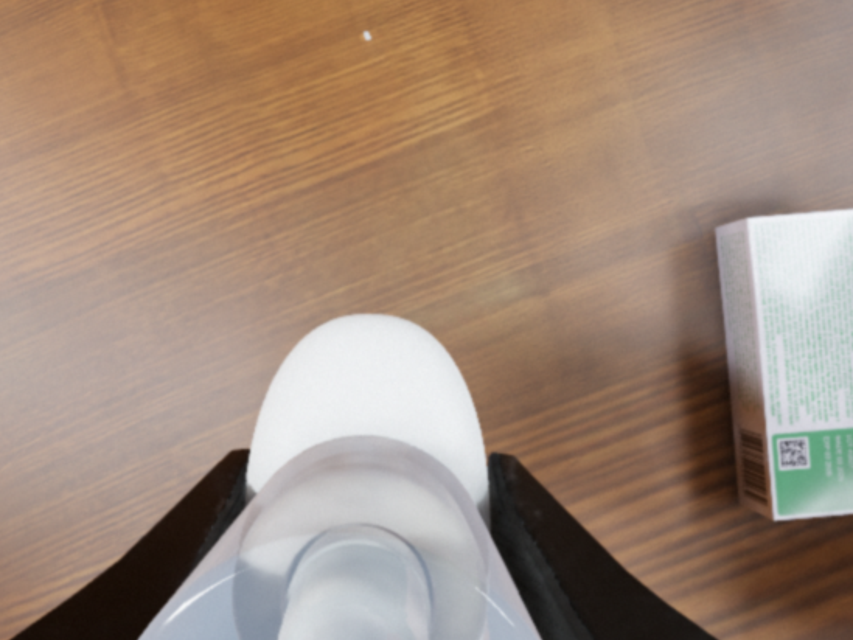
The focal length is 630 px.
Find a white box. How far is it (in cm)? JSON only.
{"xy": [821, 314], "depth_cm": 24.3}
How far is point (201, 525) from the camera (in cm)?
7.2
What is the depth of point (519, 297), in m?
0.266
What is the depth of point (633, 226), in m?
0.268
